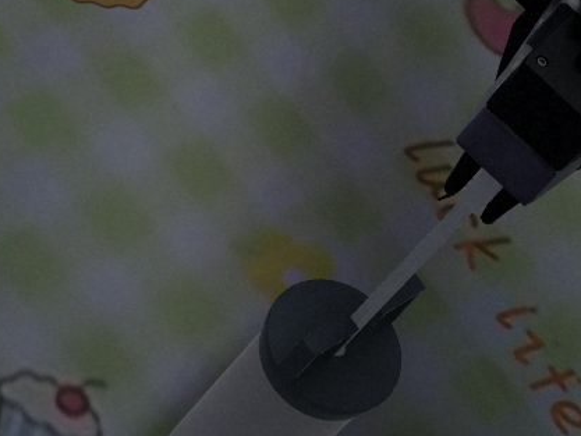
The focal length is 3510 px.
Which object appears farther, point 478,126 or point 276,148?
point 276,148

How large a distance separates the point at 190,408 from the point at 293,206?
11.1 cm

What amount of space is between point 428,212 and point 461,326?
0.172 ft

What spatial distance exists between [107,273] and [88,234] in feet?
0.06

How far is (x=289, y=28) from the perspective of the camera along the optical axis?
144.7cm

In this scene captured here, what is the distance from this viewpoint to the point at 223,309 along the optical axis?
1.36 meters

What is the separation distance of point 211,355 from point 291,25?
169mm

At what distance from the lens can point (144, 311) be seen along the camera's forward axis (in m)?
1.34

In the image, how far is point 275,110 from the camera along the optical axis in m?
1.42

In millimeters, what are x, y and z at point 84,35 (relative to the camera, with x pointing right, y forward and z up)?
(-82, 1400, 73)

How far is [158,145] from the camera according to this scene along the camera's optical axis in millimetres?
1388

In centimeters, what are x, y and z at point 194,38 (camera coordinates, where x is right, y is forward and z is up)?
(-3.9, 142.3, 7.3)

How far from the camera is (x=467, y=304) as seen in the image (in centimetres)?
141.3

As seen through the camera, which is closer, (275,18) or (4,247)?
(4,247)

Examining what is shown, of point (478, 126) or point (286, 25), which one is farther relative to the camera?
point (286, 25)

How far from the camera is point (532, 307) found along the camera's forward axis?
1.43 meters

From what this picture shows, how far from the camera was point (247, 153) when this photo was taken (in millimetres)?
1405
